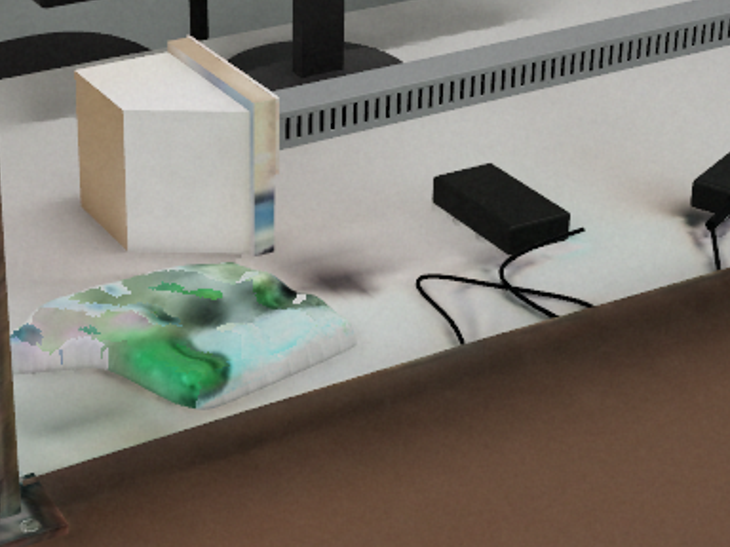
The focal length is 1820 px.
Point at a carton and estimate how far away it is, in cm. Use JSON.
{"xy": [200, 149], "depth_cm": 151.5}
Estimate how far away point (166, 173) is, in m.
1.53
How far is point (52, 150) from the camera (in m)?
1.75
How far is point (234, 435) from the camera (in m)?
1.27
